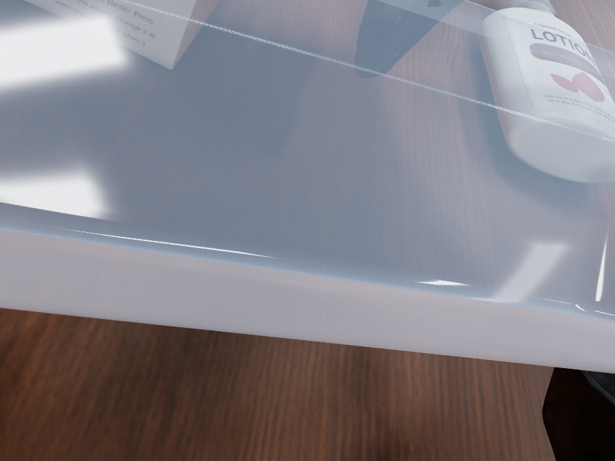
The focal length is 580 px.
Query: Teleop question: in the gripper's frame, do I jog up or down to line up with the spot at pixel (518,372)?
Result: down
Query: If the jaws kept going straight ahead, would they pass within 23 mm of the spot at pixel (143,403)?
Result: No.
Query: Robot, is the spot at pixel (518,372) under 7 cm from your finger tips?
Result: No.
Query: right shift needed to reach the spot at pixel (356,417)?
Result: Yes.
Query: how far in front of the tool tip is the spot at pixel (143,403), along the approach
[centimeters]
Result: 2.1
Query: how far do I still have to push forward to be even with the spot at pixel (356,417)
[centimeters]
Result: 3.2
